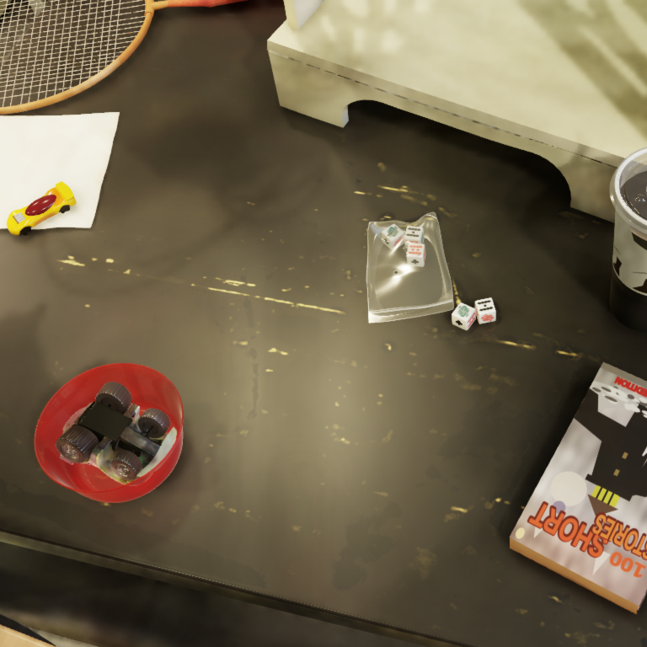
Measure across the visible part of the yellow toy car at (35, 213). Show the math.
Real span ≈ 7.2 cm
Endpoints: (9, 230), (72, 191)
Span in the image = √((72 - 9)² + (230 - 191)²) = 74 px
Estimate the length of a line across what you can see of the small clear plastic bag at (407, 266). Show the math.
Real span ≈ 7.5 cm
Endpoints: (366, 273), (446, 261)
Span in the image = √((446 - 366)² + (273 - 261)²) = 81 px
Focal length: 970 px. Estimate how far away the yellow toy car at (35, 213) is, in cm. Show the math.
Depth = focal length · real span / span in the image = 970 · 7.2 / 74 = 94.4 cm
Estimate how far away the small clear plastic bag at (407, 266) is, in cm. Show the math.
Depth = focal length · real span / span in the image = 970 · 7.5 / 81 = 89.8 cm
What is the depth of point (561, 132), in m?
0.878
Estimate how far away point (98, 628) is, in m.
1.099
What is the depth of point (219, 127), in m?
1.037
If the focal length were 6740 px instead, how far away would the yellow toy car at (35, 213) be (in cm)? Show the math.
Depth = focal length · real span / span in the image = 6740 · 7.2 / 74 = 655.8 cm
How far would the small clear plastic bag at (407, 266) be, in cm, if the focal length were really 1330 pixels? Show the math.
Depth = focal length · real span / span in the image = 1330 · 7.5 / 81 = 123.1 cm
